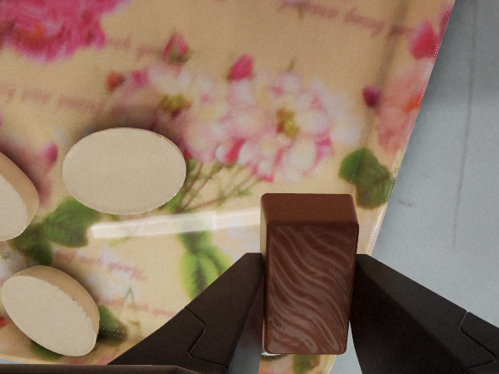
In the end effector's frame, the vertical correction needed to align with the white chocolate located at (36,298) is 1.5 inches down.
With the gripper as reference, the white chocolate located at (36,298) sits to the left.
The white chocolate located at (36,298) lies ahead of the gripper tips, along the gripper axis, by 1.9 inches.
